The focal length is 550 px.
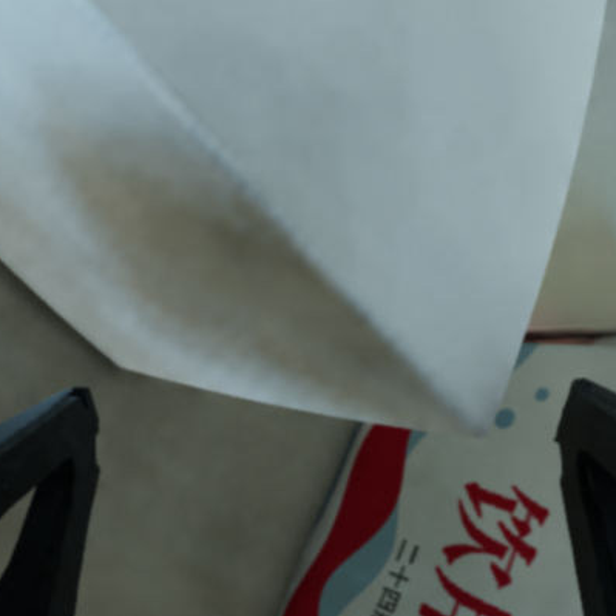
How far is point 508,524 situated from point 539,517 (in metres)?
0.017

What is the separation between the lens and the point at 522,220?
0.100 m

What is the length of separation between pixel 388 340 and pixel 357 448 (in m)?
0.281

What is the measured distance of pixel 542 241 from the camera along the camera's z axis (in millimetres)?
105

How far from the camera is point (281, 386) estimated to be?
12.7cm

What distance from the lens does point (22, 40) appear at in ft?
0.206

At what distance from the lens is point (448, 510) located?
0.280 m

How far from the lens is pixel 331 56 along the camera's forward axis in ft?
0.235

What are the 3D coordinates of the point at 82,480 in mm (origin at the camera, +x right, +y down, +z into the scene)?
(-42, 34, 95)

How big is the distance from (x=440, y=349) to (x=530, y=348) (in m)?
0.238

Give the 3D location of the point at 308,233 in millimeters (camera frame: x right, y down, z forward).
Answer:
(0, -9, 69)

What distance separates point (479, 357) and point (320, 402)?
0.042 metres

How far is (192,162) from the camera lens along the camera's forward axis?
2.59 inches

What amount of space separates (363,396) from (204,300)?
36mm

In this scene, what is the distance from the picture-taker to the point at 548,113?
0.110 meters

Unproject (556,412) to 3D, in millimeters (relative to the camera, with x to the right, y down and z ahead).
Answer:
(129, 59, 266)

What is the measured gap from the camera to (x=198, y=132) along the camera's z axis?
0.198ft
